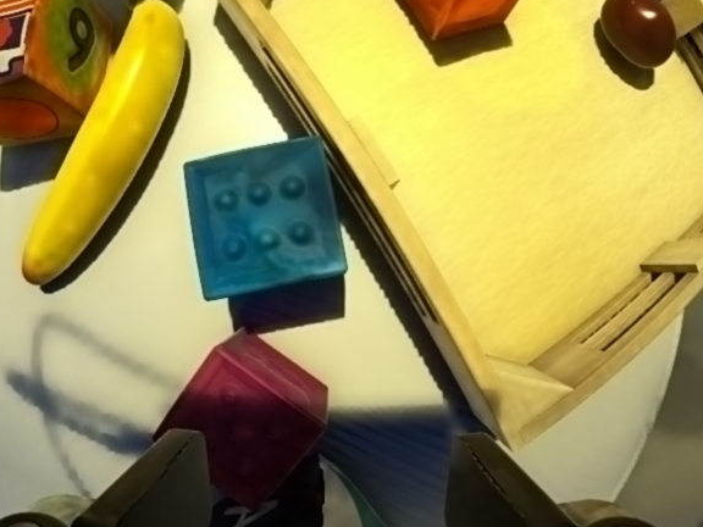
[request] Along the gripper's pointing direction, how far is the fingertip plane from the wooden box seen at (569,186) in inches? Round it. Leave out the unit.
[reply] 5
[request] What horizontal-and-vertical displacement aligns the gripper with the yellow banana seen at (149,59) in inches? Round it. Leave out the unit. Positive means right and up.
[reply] [-3, 6]
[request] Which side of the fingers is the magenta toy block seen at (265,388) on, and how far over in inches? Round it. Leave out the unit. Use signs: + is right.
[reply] -1
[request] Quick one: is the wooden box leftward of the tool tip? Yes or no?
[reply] No.
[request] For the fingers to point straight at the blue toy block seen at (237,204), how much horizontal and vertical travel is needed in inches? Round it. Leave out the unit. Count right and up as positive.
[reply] [-1, 3]
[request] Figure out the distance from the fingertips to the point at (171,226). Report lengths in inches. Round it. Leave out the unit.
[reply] 6
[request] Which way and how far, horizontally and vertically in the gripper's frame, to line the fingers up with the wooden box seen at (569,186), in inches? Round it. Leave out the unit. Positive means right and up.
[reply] [5, 4]
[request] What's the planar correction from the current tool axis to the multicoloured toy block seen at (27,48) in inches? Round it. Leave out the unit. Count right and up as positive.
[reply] [-5, 6]
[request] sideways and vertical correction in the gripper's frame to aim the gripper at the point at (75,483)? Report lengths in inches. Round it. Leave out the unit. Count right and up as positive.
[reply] [-7, -4]
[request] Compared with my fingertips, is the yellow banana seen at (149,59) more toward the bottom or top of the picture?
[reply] Top.
